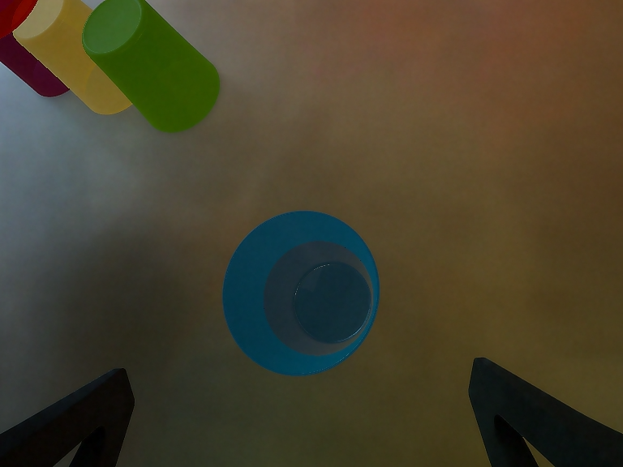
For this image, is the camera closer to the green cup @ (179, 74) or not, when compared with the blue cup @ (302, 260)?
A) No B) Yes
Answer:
A
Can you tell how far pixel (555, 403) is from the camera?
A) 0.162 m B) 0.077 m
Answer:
B
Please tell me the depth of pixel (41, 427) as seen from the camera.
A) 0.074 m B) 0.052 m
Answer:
A
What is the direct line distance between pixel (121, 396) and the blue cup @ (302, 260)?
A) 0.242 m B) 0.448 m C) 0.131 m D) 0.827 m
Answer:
C
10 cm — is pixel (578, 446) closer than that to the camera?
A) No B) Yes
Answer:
B
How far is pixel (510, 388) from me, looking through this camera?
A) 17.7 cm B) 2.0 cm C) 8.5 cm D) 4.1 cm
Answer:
C
